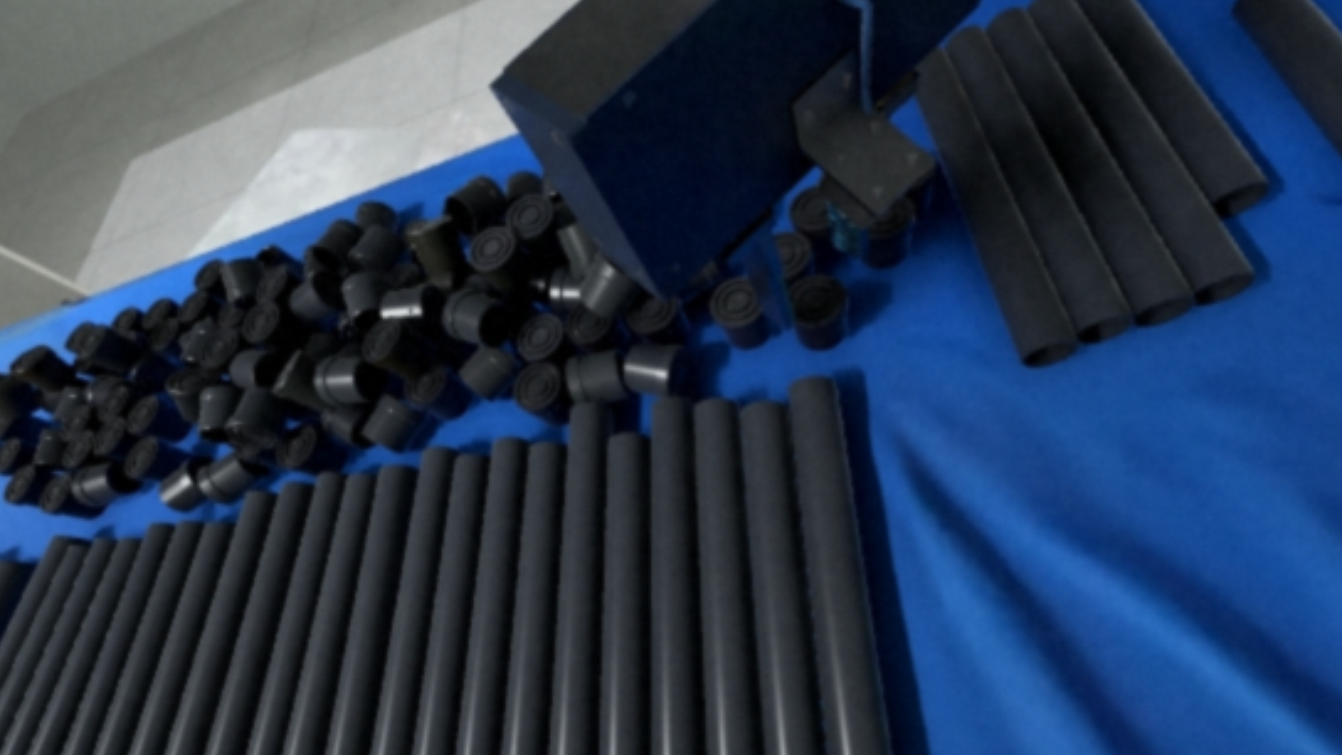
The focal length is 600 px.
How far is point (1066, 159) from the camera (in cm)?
31.7
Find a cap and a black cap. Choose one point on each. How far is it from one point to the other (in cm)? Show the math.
Cap: pixel (812, 312), depth ≈ 32.0 cm
Black cap: pixel (336, 235), depth ≈ 44.8 cm
Offset in the image plane ≈ 33.0 cm
Depth offset = 44.8 - 32.0 = 12.8 cm
Straight-line distance = √(offset in the image plane² + depth offset²) = √(33.0² + 12.8²) = 35.4 cm
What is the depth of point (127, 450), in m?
0.483
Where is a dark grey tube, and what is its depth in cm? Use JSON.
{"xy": [765, 447], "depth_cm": 30.0}
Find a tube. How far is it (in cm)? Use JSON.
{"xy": [1052, 99], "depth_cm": 33.1}
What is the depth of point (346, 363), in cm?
38.5
